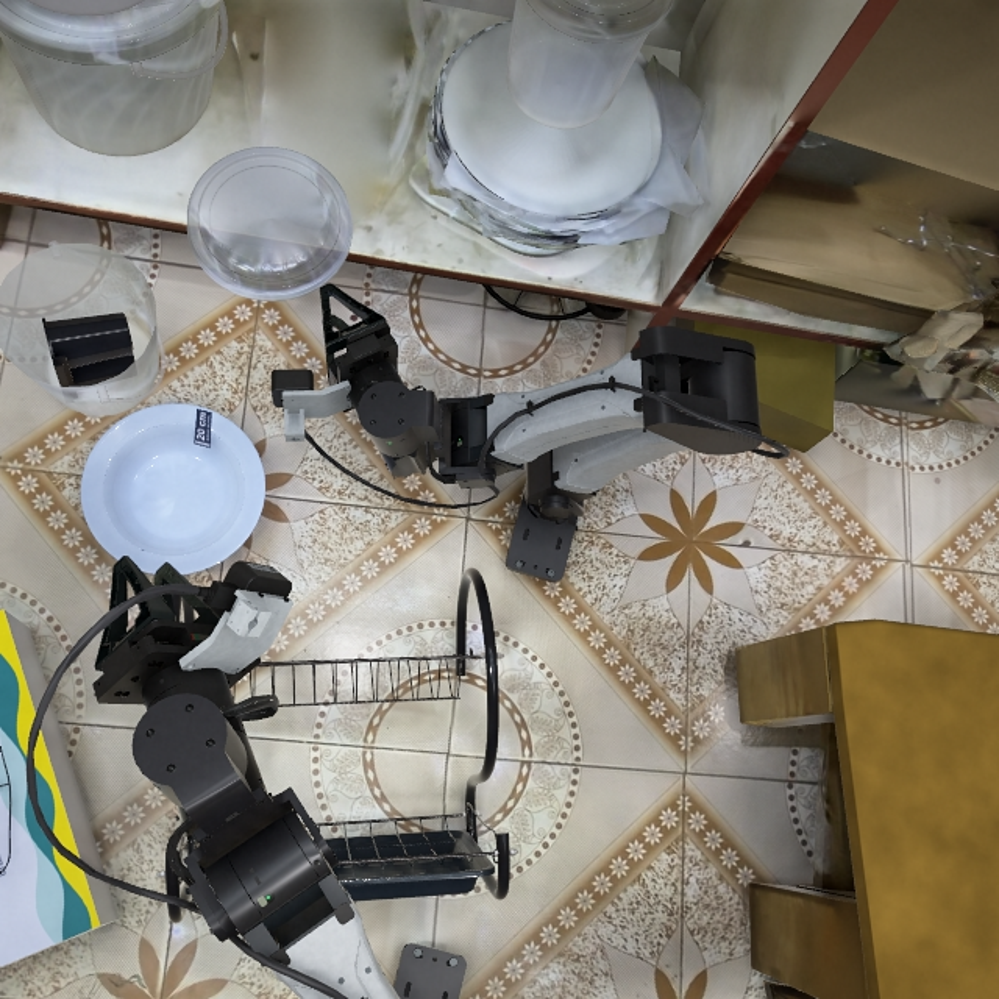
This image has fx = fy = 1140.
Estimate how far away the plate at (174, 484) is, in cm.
124.6
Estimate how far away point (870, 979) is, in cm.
103.1
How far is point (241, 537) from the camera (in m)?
1.279
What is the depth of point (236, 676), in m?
0.836
